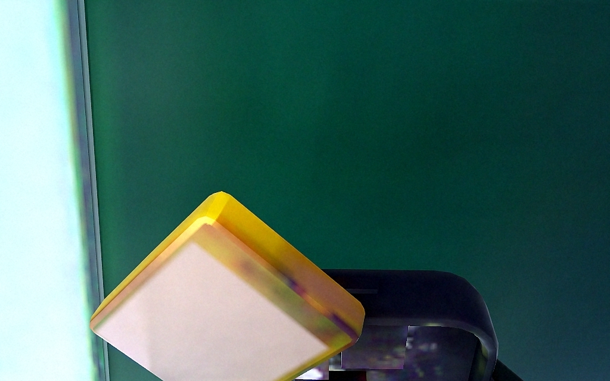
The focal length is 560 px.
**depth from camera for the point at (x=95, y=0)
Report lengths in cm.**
12.1cm

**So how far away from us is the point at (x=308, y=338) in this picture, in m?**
0.074m

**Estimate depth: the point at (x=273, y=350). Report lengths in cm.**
7.7cm

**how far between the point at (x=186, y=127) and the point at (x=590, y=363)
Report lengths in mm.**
146mm

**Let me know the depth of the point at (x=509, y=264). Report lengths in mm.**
158mm

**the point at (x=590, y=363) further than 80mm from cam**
yes

